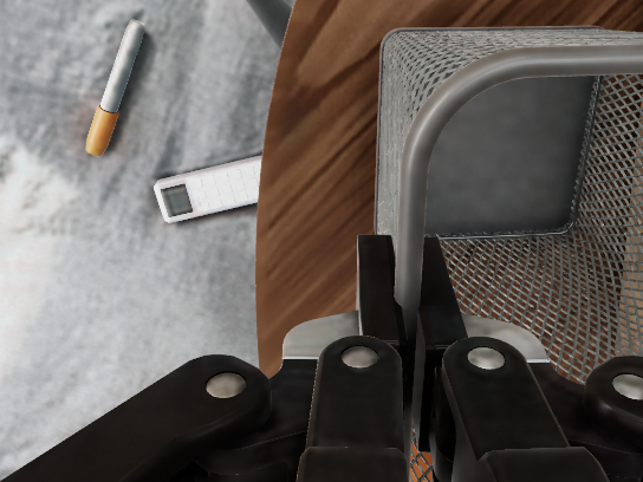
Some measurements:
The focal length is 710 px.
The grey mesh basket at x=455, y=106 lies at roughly 101 mm from the camera.
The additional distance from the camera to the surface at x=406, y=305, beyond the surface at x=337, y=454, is 38 mm.
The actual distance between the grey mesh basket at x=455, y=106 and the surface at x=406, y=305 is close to 33 mm.
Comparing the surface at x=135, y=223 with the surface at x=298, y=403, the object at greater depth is the surface at x=135, y=223.
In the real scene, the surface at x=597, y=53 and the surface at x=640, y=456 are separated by 55 mm, point to point.
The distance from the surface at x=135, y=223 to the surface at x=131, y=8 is 225 mm.
